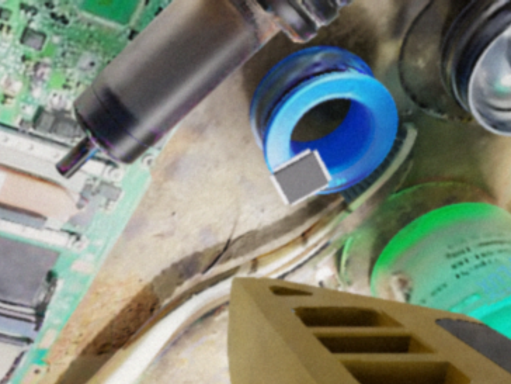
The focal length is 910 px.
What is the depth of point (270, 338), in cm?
10.6
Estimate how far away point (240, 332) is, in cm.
12.8
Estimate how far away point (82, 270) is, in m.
0.302
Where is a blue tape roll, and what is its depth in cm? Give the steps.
Location: (347, 163)
Endpoints: (291, 54), (355, 182)
Span in the image = √((355 − 291)² + (182 − 54)²) = 143 px
True span ≈ 4.3 cm
Distance from the camera = focal length × true span ÷ span in the image = 910 × 4.3 ÷ 143 = 27.4 cm
